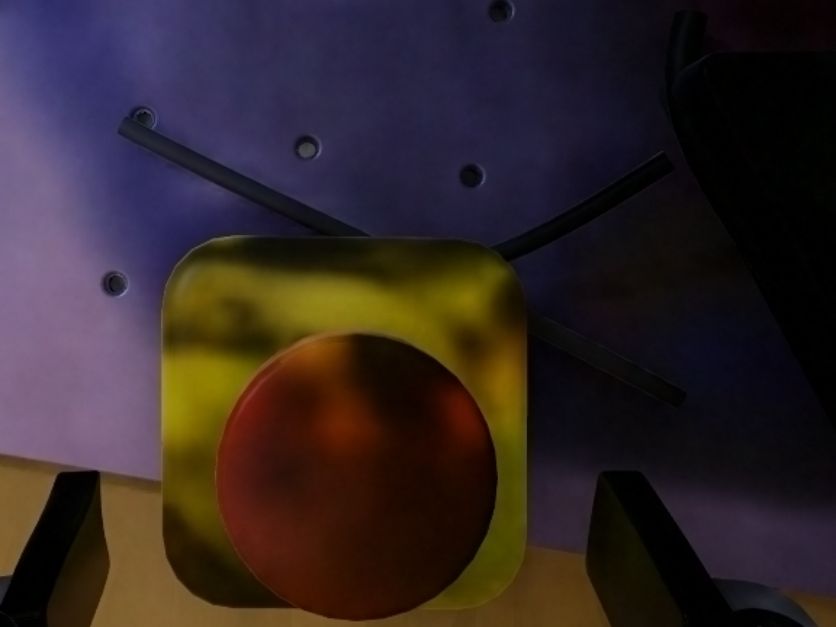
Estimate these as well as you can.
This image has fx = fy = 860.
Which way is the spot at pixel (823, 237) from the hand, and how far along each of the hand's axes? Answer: right by 10.6 cm; up by 3.7 cm; forward by 3.8 cm
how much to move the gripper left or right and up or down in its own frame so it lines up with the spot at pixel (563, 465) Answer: right by 5.7 cm; down by 2.1 cm
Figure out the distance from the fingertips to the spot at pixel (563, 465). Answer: 7.3 cm
